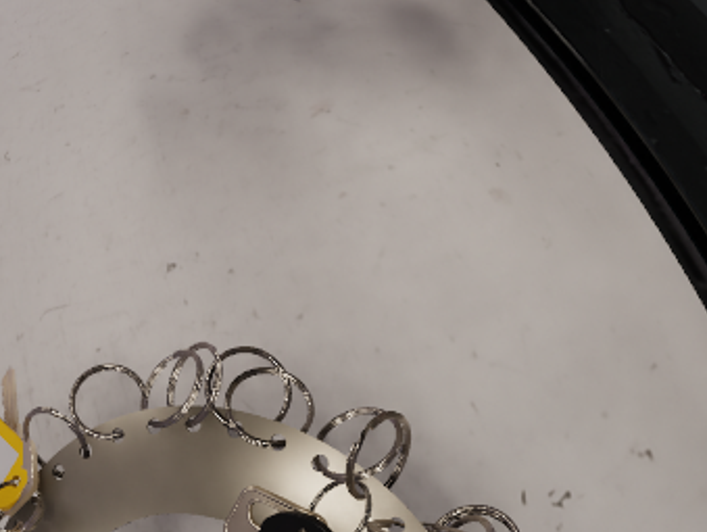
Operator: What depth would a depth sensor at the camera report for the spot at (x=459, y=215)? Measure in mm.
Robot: approximately 235 millimeters
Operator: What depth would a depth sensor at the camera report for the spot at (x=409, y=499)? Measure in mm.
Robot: approximately 189 millimeters
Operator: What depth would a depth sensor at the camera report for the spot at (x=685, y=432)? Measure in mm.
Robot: approximately 185 millimeters
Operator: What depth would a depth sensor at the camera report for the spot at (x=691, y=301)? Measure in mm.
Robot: approximately 208 millimeters
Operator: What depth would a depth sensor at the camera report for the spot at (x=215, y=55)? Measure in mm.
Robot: approximately 292 millimeters
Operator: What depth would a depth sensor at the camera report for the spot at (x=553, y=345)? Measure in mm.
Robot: approximately 207 millimeters
